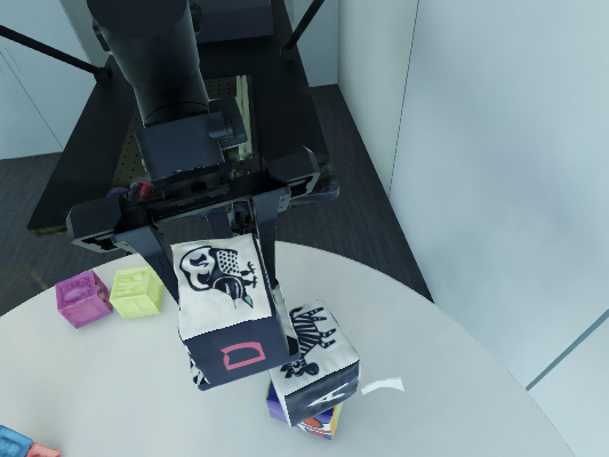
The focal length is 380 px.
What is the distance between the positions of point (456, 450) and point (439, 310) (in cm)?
18.0

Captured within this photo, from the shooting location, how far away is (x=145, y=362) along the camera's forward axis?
523 mm

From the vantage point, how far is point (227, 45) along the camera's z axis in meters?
1.232

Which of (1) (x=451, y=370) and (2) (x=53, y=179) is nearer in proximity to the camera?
(1) (x=451, y=370)

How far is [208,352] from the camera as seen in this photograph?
0.245m

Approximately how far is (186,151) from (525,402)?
1.585 ft

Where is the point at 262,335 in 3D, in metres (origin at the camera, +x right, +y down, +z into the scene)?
(-0.028, 0.070, 0.250)

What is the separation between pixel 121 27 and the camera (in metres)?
0.217

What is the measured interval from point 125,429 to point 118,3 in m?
0.466

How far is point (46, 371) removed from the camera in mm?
522

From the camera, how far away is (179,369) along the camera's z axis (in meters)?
0.514

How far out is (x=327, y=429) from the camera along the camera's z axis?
41.0 centimetres

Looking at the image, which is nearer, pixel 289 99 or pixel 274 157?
pixel 274 157

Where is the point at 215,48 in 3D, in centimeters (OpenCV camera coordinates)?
(-28.8, -57.8, 121.9)

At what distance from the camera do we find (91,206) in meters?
0.267

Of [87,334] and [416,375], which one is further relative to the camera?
[87,334]

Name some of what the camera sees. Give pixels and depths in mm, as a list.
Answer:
- magenta block [88, 297]: 535 mm
- yellow green block [145, 294]: 533 mm
- patterned toy block [217, 278]: 257 mm

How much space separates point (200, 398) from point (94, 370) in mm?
161
